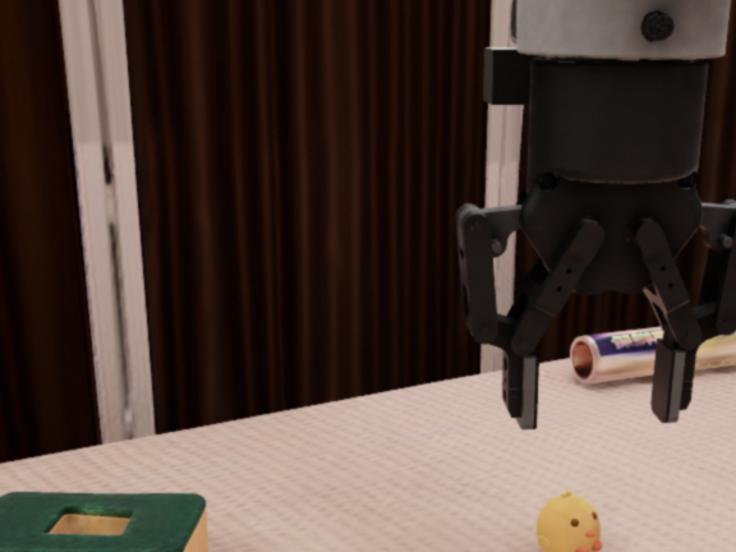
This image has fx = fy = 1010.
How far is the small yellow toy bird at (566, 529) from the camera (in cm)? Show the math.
Actual size ≈ 3.4 cm
Edges: (540, 547), (595, 511)
Size in pixels = √((595 − 540)² + (547 − 511)²) = 66 px
Distance = focal length × actual size ÷ size in pixels = 1010 × 3.4 ÷ 66 = 52.0 cm
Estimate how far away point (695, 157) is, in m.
0.429
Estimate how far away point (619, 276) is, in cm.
45.6
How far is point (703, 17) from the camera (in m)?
0.392
